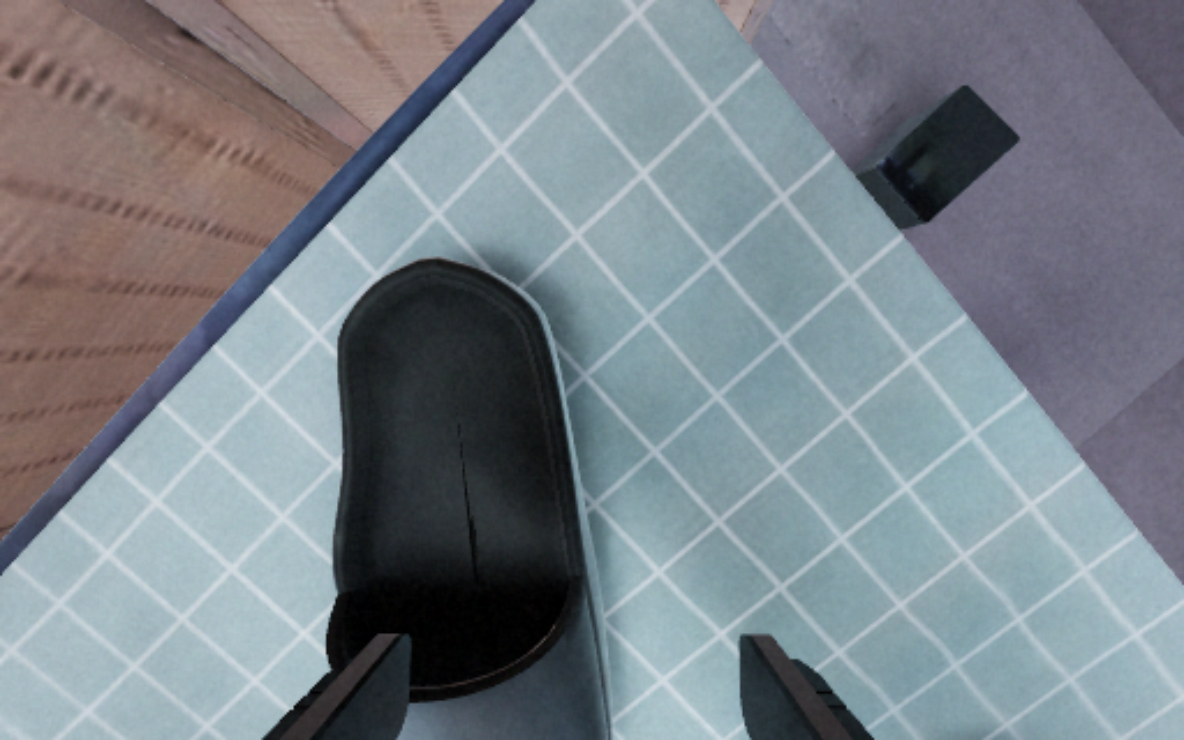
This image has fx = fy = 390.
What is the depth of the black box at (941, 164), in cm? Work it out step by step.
Physical span ≈ 18.4 cm
Edge pixels: (904, 121), (963, 189)
Apparent span = √((963 − 904)² + (189 − 121)²) = 90 px
Distance from the camera = focal length × physical span / apparent span = 390 × 18.4 / 90 = 79.7 cm
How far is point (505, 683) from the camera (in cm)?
12.5
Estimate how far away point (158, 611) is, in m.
0.196
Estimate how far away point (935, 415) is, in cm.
18.2
